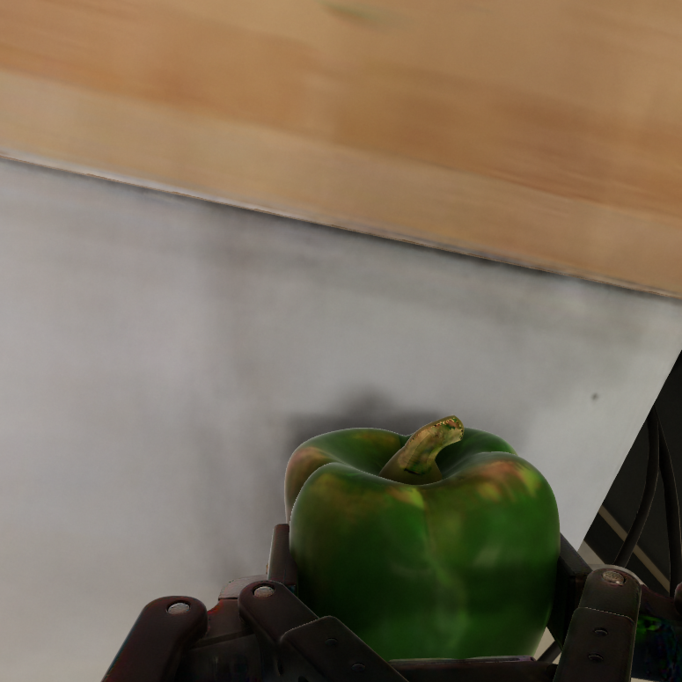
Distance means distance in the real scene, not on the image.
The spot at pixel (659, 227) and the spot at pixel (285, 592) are 151 millimeters apart.
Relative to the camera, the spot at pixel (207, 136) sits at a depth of 195 millimeters.
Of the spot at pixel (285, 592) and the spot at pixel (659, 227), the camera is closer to the spot at pixel (285, 592).
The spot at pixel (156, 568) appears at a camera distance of 234 millimeters.
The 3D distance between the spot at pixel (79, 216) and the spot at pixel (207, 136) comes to 52 millimeters.
